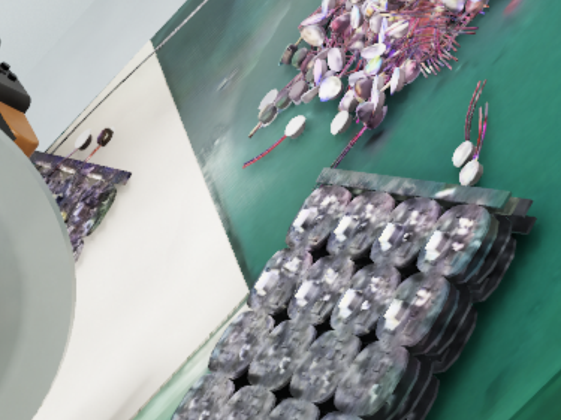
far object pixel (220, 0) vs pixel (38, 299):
pixel (220, 0)
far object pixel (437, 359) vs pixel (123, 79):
pixel (123, 79)
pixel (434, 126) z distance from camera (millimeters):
806
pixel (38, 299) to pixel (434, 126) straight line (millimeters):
144
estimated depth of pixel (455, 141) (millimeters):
791
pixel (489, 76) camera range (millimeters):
797
